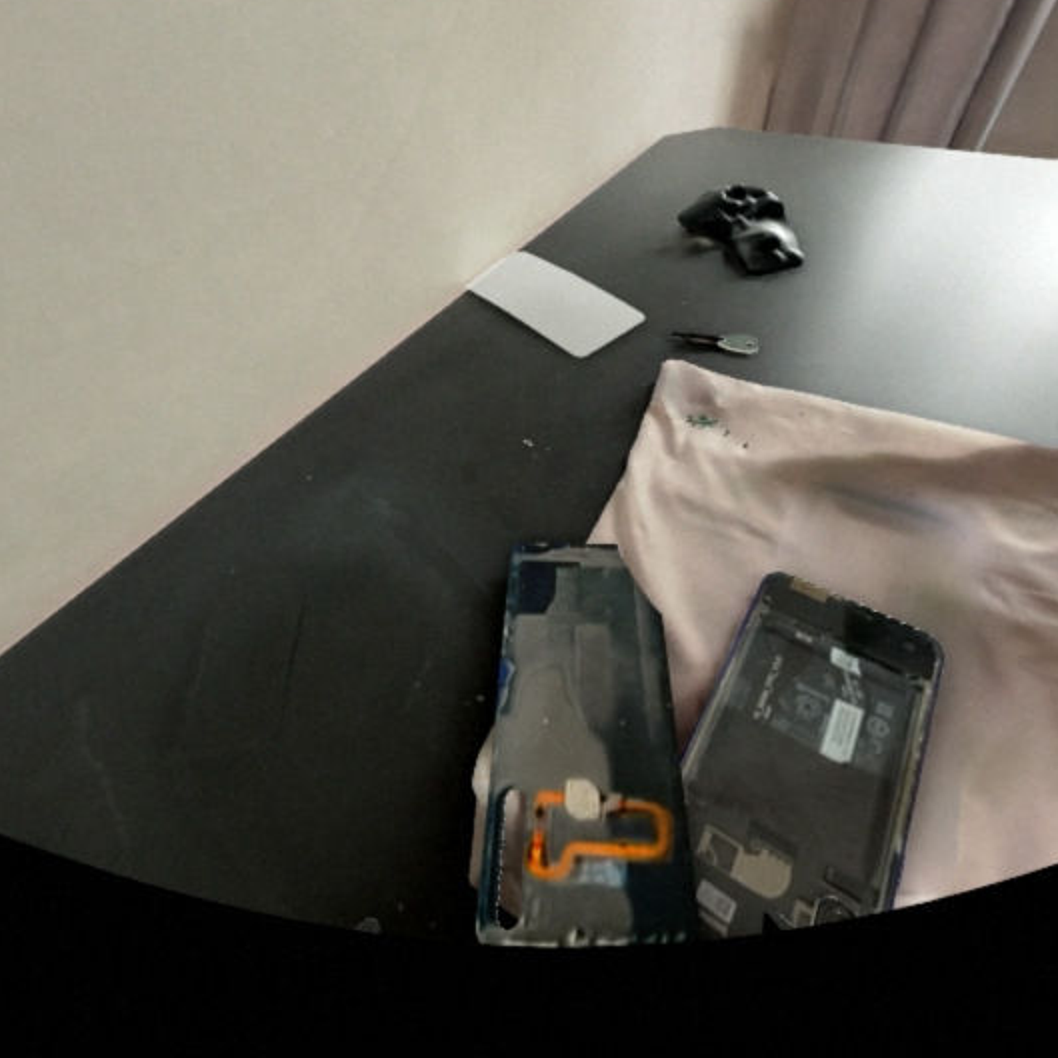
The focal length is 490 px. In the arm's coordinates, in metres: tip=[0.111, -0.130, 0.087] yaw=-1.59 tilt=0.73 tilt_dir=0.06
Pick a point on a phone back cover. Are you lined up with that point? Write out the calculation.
Phone back cover: at (581, 843)
Spot straight below the gripper: (581, 924)
Error right in the image: about 0.001 m
Error up in the image: about 0.022 m
Image right, in the arm's axes = (cos(yaw), sin(yaw)) = (cos(-1.59), sin(-1.59)) = (-0.019, -1.000)
Image up, in the arm's axes = (-sin(yaw), cos(yaw)) = (1.000, -0.019)
Move = error right * image right + error up * image up = 0.001 * (-0.019, -1.000) + 0.022 * (1.000, -0.019) = (0.022, -0.001) m
Target = tip + move = (0.111, -0.130) + (0.022, -0.001) = (0.133, -0.131) m
Length of the move = sqrt(0.022^2 + (-0.001)^2) = 0.022 m
Lined up (within 0.02 m)? 0.022 >= 0.02, so no
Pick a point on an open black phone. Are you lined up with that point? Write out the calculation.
Open black phone: at (833, 759)
Spot straight below the gripper: (581, 924)
Error right in the image: about 0.093 m
Error up in the image: about 0.048 m
Image right, in the arm's axes = (cos(yaw), sin(yaw)) = (cos(-1.59), sin(-1.59)) = (-0.019, -1.000)
Image up, in the arm's axes = (-sin(yaw), cos(yaw)) = (1.000, -0.019)
Move = error right * image right + error up * image up = 0.093 * (-0.019, -1.000) + 0.048 * (1.000, -0.019) = (0.046, -0.094) m
Target = tip + move = (0.111, -0.130) + (0.046, -0.094) = (0.157, -0.224) m
Length of the move = sqrt(0.046^2 + (-0.094)^2) = 0.105 m
Lined up (within 0.02 m)? 0.105 >= 0.02, so no
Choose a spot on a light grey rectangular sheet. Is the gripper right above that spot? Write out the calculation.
Light grey rectangular sheet: at (581, 319)
Spot straight below the gripper: (581, 924)
Error right in the image: about 0.004 m
Error up in the image: about 0.362 m
Image right, in the arm's axes = (cos(yaw), sin(yaw)) = (cos(-1.59), sin(-1.59)) = (-0.019, -1.000)
Image up, in the arm's axes = (-sin(yaw), cos(yaw)) = (1.000, -0.019)
Move = error right * image right + error up * image up = 0.004 * (-0.019, -1.000) + 0.362 * (1.000, -0.019) = (0.362, -0.011) m
Target = tip + move = (0.111, -0.130) + (0.362, -0.011) = (0.473, -0.141) m
Length of the move = sqrt(0.362^2 + (-0.011)^2) = 0.362 m
Lined up (within 0.02 m)? 0.362 >= 0.02, so no
